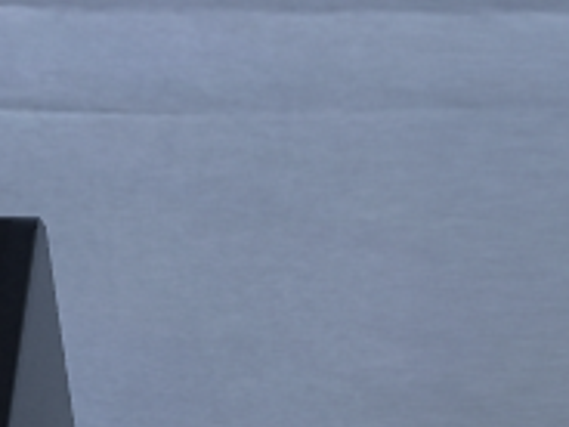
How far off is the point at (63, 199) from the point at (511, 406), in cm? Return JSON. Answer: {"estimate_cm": 7.5}
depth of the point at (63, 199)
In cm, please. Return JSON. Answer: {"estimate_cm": 23.4}
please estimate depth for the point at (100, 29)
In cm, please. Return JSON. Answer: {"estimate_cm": 21.2}
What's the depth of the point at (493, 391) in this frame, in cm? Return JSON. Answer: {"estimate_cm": 26.4}
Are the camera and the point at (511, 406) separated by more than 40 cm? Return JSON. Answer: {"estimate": false}
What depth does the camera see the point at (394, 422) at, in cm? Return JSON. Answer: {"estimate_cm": 26.9}
